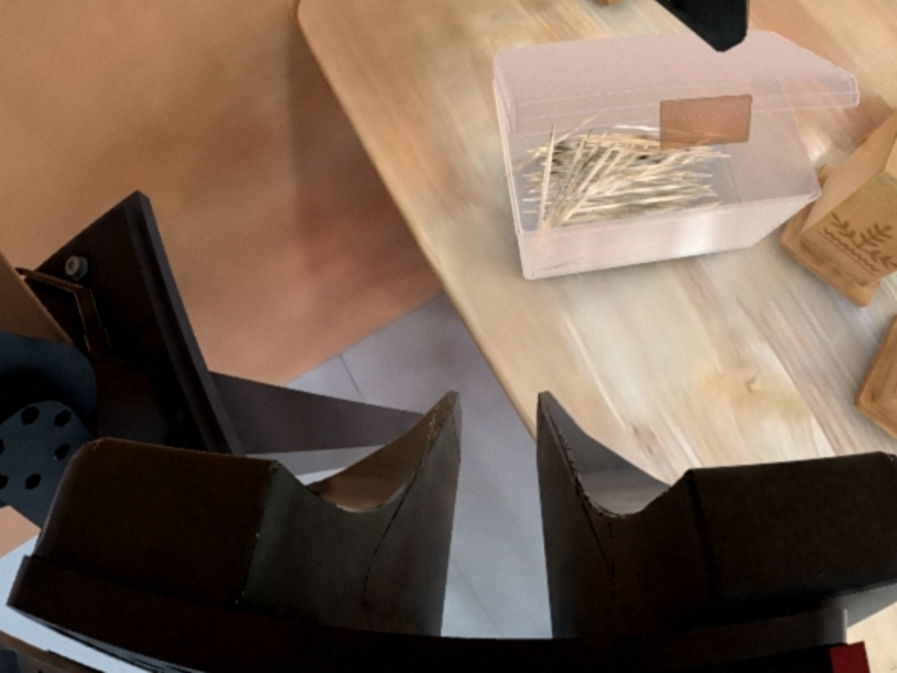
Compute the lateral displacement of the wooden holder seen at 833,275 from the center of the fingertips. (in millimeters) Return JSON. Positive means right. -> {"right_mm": 154}
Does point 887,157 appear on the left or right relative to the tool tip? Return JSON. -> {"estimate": "right"}
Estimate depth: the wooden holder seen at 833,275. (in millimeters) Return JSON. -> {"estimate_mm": 249}
